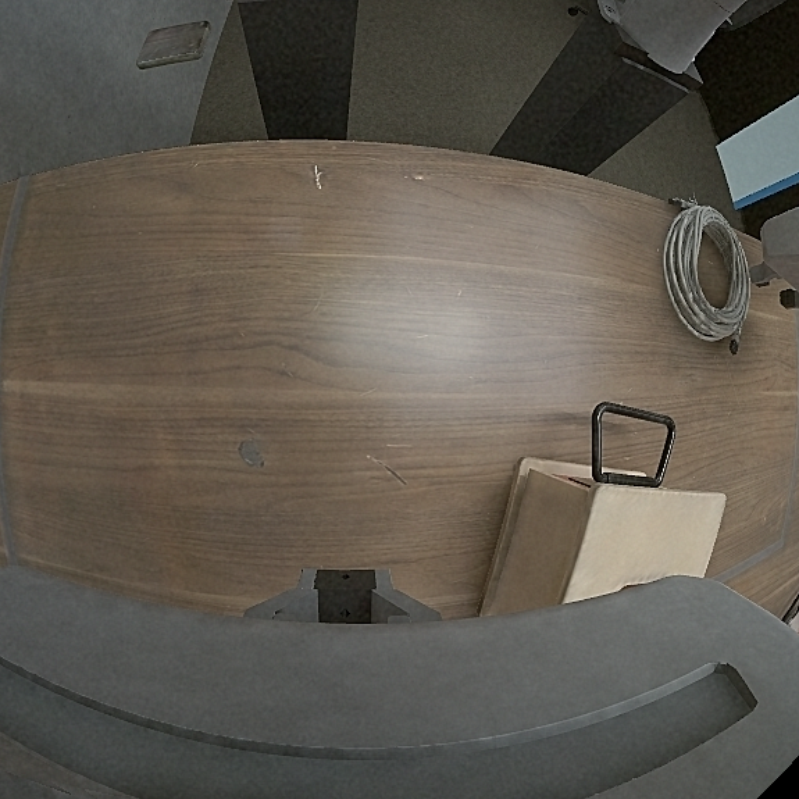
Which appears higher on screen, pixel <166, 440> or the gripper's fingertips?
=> pixel <166, 440>
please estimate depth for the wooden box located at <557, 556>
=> ~0.227 m
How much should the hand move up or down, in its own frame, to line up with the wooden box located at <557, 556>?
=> 0.046 m down
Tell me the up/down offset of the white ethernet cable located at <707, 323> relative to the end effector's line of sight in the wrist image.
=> 0.131 m up
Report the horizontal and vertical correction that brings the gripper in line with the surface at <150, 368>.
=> 0.162 m to the left and 0.082 m up
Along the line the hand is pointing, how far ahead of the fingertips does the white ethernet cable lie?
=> ~0.178 m
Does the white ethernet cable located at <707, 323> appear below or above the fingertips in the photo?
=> above
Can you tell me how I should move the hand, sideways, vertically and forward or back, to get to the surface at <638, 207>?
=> 0.298 m to the right, 0.254 m up and 0.195 m forward
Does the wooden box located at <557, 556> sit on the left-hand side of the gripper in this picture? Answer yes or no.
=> no
